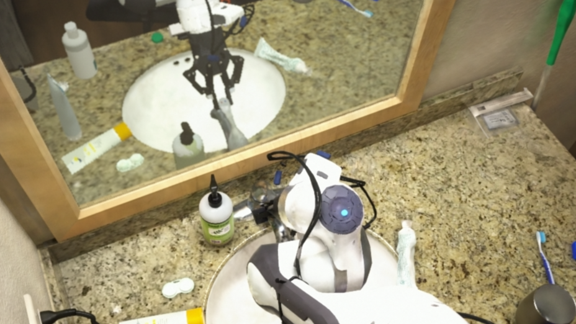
**Question:** Work out which of the mop handle at 570,3 and the clear flat plastic packet at 497,120 is closer to the camera. Answer in a sentence.
**Answer:** The mop handle is nearer the lens.

**Question:** Work out which of the soap bottle at 222,229 and point 459,87 is closer to the camera. Answer in a sentence.
**Answer:** The soap bottle at 222,229 is nearer the lens.

**Question:** Estimate depth: the silver metal cup at 542,310. In centimetres, please. Tell me briefly.
**Answer:** 119 centimetres or so.

**Question:** Range to the crumpled white toothpaste tube at 403,279? In centimetres, please. Answer in a sentence.
**Answer:** That's 120 centimetres.

**Question:** How far does point 433,71 lie from the point of view of this shot? In centimetres, please. Tell me briefly.
**Answer:** Approximately 131 centimetres.

